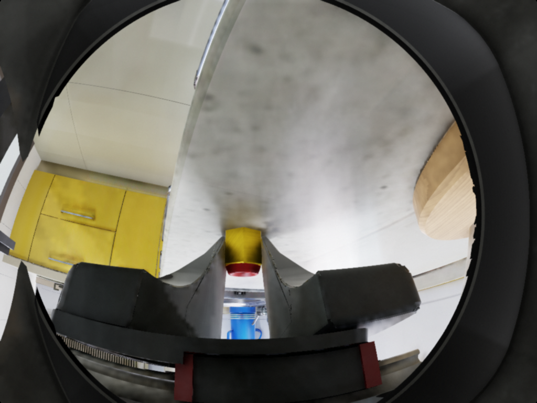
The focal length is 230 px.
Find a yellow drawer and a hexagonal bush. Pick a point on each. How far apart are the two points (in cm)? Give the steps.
Yellow drawer: at (52, 250), depth ≈ 94.5 cm
Hexagonal bush: at (250, 247), depth ≈ 13.2 cm
Offset across the image ≈ 133.7 cm
Depth offset = 94.5 − 13.2 = 81.3 cm
Straight-line distance = √(offset across the image² + depth offset²) = √(133.7² + 81.3²) = 156.5 cm
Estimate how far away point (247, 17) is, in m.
0.037
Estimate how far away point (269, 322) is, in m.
0.112
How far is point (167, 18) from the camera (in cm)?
57.5
